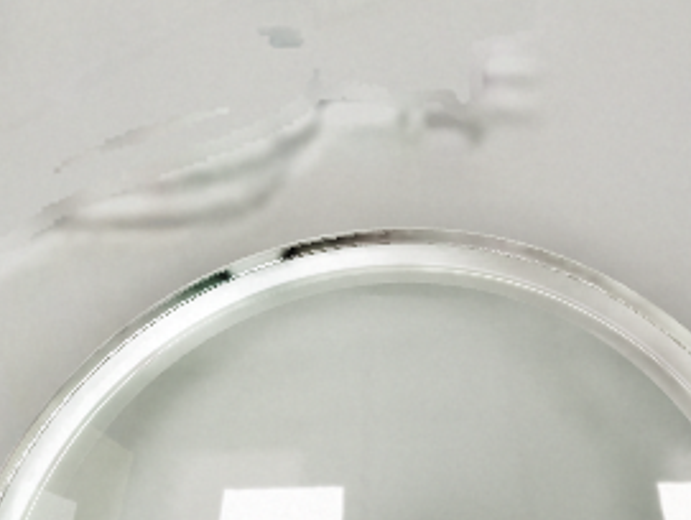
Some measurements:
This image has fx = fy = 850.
Prompt: What distance separates point 363,70 from the camera in inches?
Response: The estimated depth of point 363,70 from the camera is 9.2 inches.

Prompt: how far away is point 54,151 from the camera in this shot
I need it in inches.
Response: From the lens, point 54,151 is about 9.4 inches away.

Prompt: Less than 4 inches between the lens and point 207,103? Return a boolean.
Response: false

Prompt: depth from camera for point 34,103
I need it in inches.
Response: Looking through the camera, point 34,103 is about 9.4 inches away.

Prompt: Camera-to-point 434,192 range in inches?
Response: Along the camera's viewing axis, point 434,192 is 9.0 inches out.

Prompt: I'd like to know the distance between point 126,266 and point 34,103. I need it in inches.
Response: The vector from point 126,266 to point 34,103 has a length of 2.1 inches.

